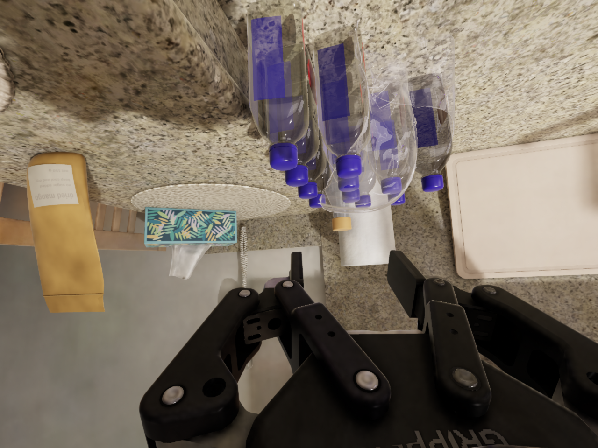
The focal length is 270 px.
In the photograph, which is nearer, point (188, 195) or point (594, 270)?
point (188, 195)

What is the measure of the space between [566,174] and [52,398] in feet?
6.324

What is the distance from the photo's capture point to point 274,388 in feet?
2.860

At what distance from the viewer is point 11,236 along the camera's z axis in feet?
1.874

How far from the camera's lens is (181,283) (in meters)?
1.014

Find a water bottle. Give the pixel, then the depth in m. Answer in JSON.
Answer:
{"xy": [341, 82], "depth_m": 0.316}

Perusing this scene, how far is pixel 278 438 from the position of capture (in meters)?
0.061

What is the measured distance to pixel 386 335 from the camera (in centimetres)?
9.3

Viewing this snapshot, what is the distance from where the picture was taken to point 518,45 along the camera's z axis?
1.243 feet

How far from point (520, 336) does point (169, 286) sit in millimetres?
1104

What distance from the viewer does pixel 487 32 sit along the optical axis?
13.90 inches

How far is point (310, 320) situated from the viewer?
0.295ft

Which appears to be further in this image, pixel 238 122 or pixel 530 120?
pixel 530 120

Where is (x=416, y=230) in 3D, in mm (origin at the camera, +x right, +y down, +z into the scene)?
(350, 20, 806)

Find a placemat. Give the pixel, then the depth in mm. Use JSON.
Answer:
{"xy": [215, 194], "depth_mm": 598}

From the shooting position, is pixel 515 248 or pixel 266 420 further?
pixel 515 248

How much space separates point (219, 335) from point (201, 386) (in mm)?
19

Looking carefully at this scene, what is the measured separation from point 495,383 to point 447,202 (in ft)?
2.698

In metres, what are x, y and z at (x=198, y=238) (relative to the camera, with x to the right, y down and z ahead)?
(-0.267, 0.039, 0.716)
